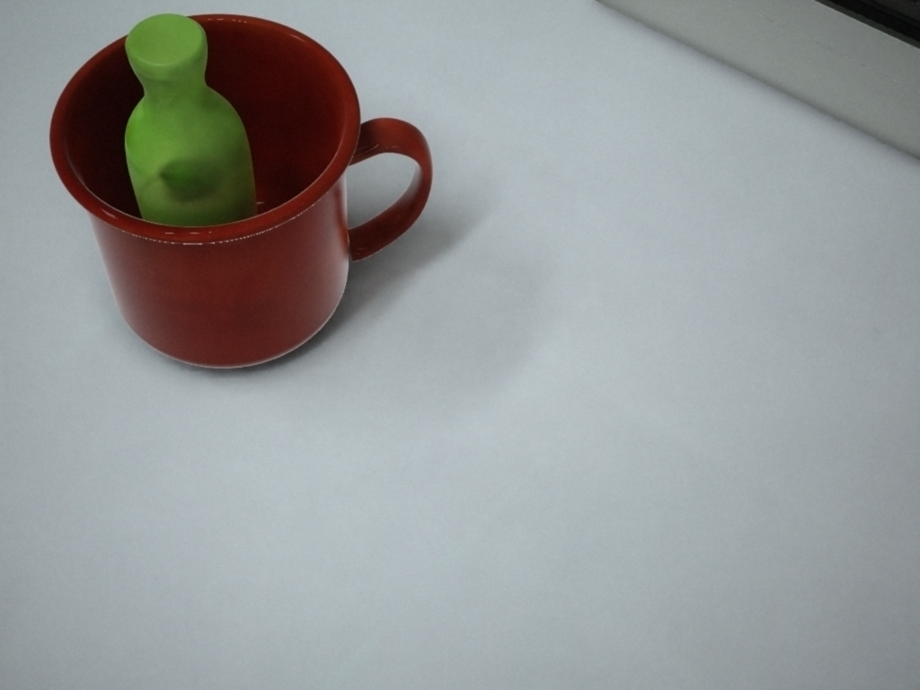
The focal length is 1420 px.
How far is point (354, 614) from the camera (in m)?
0.414
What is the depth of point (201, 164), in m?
0.394
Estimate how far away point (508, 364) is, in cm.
46.5
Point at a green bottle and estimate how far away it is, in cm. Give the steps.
Location: (173, 115)
Endpoints: (125, 130), (236, 111)
Apparent size = sqrt((236 - 125)^2 + (130 - 111)^2) = 113 px
True size ≈ 3.1 cm
Distance from the camera = focal length * true size / apparent size = 1420 * 3.1 / 113 = 39.0 cm
